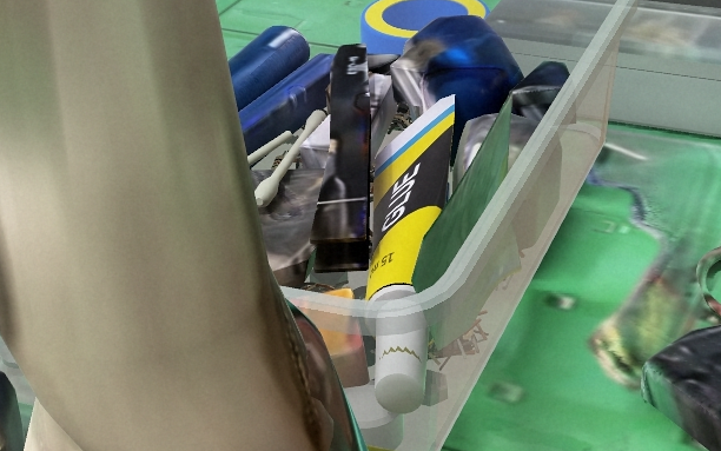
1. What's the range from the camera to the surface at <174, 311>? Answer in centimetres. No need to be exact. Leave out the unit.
21
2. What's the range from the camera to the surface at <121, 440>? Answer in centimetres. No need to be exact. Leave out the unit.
21
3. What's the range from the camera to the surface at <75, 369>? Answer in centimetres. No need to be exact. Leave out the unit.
21
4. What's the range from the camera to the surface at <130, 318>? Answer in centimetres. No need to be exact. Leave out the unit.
20
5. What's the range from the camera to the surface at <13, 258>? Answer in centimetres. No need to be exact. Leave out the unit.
20
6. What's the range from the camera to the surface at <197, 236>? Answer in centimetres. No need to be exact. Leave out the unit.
20
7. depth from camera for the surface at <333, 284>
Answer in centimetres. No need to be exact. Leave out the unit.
35
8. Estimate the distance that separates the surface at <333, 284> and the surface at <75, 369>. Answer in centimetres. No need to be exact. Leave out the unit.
14
